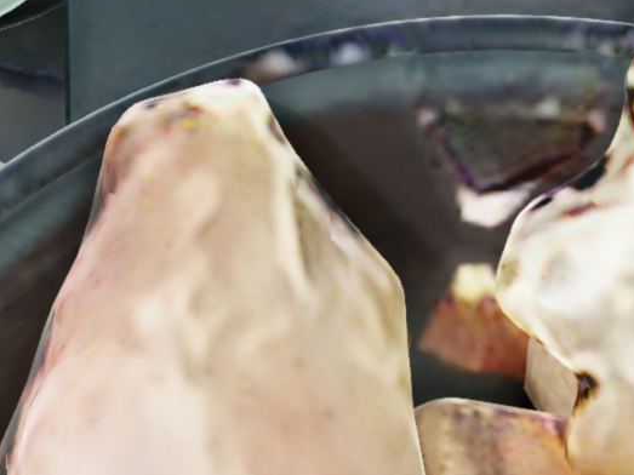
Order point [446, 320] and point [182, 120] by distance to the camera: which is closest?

Point [182, 120] is nearer the lens.

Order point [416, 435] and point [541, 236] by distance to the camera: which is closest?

Point [416, 435] is nearer the lens.

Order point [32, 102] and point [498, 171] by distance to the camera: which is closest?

Point [498, 171] is nearer the lens.

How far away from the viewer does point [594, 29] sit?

It's roughly 25.2 centimeters from the lens.

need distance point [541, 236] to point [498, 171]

~3.4 centimeters

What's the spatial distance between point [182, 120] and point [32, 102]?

roughly 85.7 centimeters

